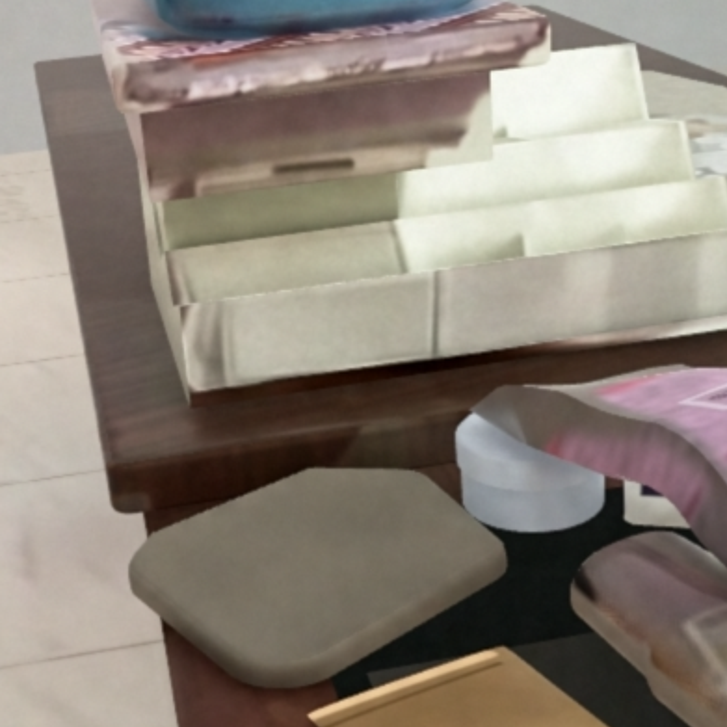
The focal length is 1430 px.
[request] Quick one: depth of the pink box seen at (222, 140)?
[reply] about 570 mm
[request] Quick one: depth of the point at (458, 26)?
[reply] about 526 mm
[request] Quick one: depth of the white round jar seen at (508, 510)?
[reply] about 528 mm
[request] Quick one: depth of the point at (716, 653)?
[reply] about 394 mm
